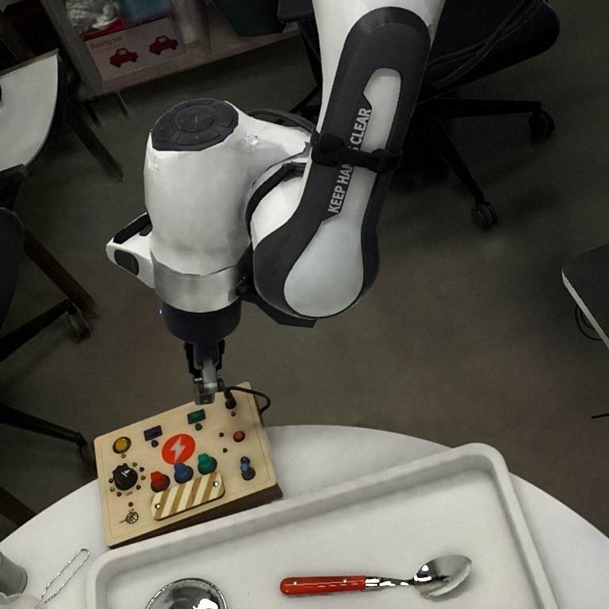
range the spot at pixel (392, 220) to the red-handled utensil @ (445, 568) - 1.5 metres
farther from camera (the spot at pixel (359, 448) vs the chair @ (24, 138)) - the chair @ (24, 138)
d_depth(the spot at pixel (563, 418), the spot at pixel (483, 507)) - 0.9 metres
the red-handled utensil @ (445, 568) camera range - 0.9 metres
spatial distance the spot at pixel (483, 507) to the chair @ (24, 138) - 1.6 metres
est. distance the spot at pixel (482, 201) to the spot at pixel (73, 342) - 1.0 metres
the spot at pixel (73, 342) depth (from camera) - 2.3 metres
